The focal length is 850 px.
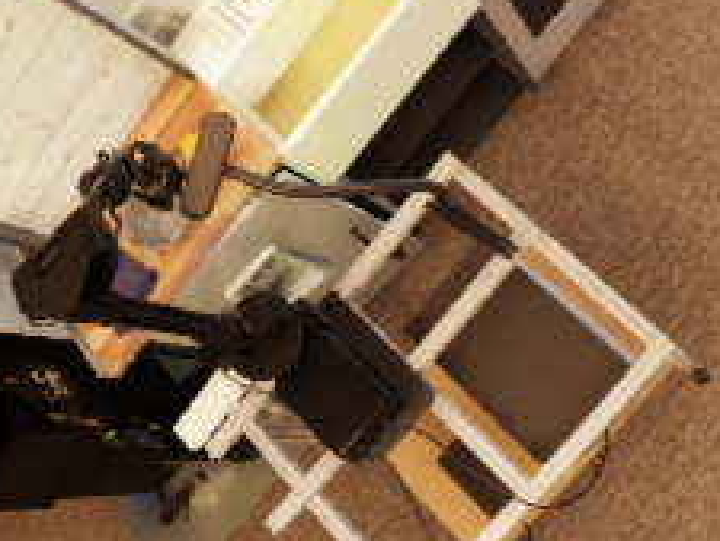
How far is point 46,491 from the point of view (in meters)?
1.380

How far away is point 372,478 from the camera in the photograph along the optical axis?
4.971 ft

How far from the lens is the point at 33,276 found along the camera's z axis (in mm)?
681

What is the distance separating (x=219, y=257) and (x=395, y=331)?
1.636 ft

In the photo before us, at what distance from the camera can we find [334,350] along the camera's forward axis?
925 mm

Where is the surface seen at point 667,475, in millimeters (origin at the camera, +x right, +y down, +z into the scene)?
(495, 334, 1291)

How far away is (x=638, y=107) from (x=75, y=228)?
1.058m

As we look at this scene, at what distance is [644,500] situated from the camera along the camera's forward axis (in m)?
1.300

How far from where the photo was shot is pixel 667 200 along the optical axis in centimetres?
136.1

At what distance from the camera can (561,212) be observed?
1.440 meters

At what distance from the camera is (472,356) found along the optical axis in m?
1.015

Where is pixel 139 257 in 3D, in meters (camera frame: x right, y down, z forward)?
(-0.307, -0.017, 1.156)

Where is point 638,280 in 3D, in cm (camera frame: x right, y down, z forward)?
(46.2, 1.8, 136.3)

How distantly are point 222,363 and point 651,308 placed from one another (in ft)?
2.532

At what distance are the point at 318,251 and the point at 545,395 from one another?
458 millimetres

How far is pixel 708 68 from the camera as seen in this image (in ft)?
4.457
